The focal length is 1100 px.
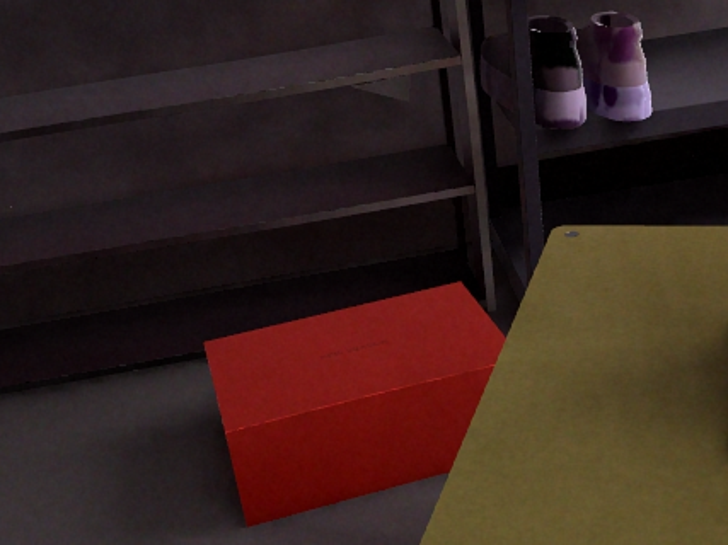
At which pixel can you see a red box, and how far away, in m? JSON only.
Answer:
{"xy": [386, 377], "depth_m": 1.111}

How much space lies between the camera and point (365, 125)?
5.199 feet

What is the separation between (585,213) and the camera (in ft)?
5.120

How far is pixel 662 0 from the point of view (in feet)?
5.123

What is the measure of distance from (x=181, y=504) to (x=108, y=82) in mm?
578

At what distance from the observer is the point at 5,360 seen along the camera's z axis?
1.479 metres

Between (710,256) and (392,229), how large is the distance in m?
0.804

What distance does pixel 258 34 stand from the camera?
59.60 inches

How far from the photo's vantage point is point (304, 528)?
1093 mm

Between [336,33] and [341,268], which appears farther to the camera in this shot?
[341,268]

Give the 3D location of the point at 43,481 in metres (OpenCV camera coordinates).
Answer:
(-0.358, 0.233, 1.236)

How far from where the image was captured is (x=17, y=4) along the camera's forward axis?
1.460 m

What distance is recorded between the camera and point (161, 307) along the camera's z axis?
5.122ft

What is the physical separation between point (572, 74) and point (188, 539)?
639 mm

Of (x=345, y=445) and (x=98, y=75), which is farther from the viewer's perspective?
(x=98, y=75)

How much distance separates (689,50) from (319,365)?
686 mm

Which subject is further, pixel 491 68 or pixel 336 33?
pixel 336 33

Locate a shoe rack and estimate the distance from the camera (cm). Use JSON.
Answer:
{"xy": [219, 208], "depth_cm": 142.5}

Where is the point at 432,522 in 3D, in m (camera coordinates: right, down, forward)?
(0.039, 0.141, 0.625)
